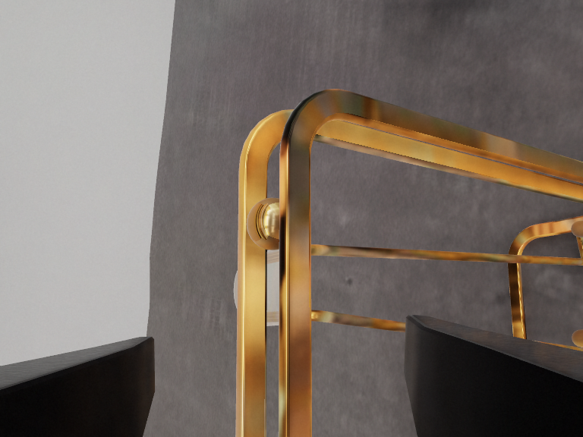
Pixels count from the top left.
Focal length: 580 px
<question>Give the 3D distance separating the gold wire cup rack near (271,280) and the surface at (254,416). (Unit: inches)</question>
<answer>2.1 inches.</answer>
<question>Depth reading at the gold wire cup rack near (271,280) in inches?</question>
<answer>6.1 inches.</answer>
<question>Estimate the distance that separates the surface at (367,370) and the surface at (197,251). (Unit: inches)</question>
<answer>8.7 inches.</answer>
